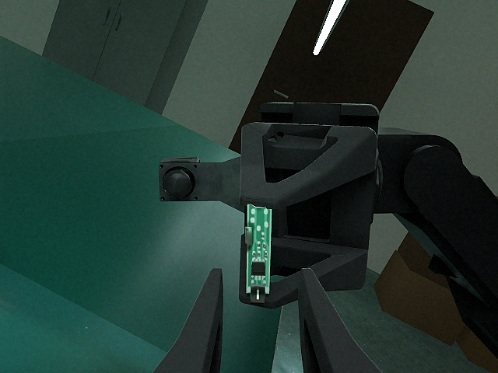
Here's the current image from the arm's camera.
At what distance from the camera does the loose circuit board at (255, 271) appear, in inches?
5.7 in
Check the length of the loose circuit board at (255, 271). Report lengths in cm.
3.6 cm
